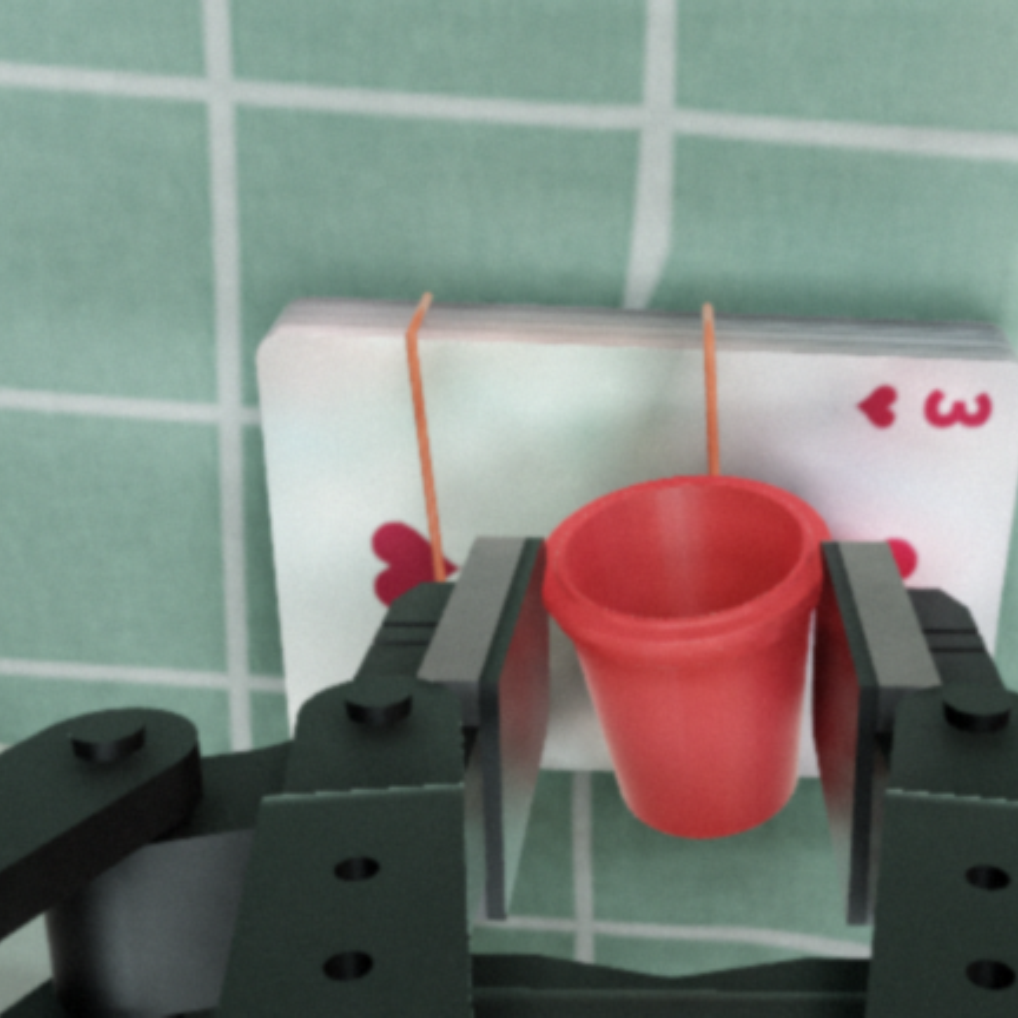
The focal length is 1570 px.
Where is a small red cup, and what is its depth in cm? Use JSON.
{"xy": [731, 590], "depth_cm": 17.4}
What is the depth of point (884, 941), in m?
0.081
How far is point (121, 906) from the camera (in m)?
0.108
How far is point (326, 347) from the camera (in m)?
0.168
